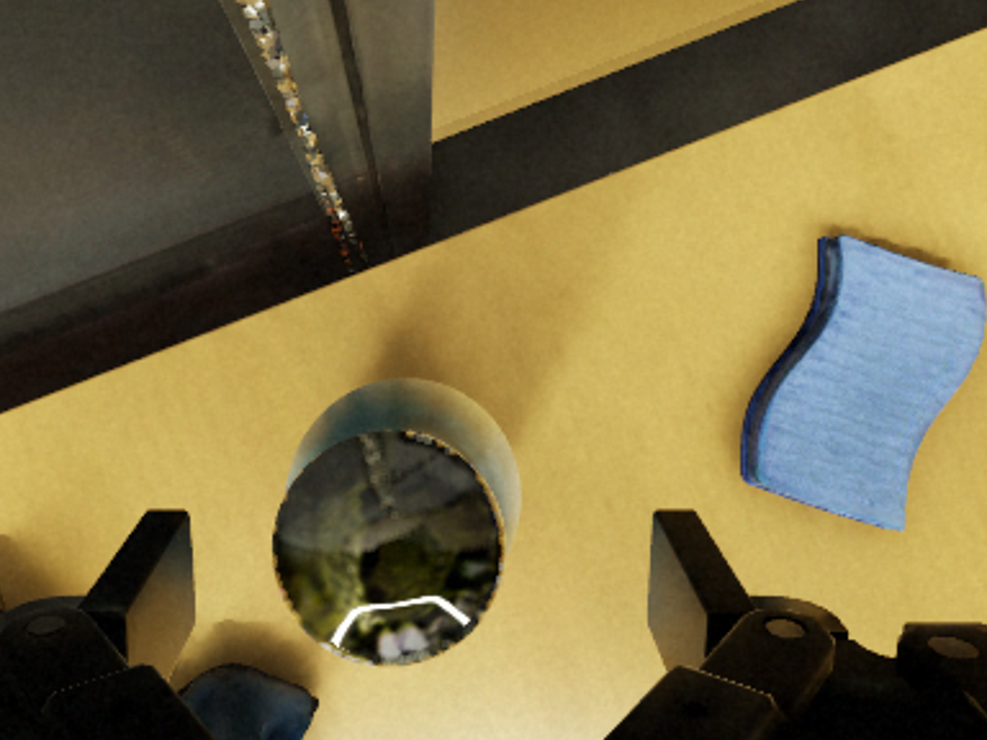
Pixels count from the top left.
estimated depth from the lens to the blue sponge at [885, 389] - 41 centimetres
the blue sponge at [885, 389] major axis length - 11 centimetres
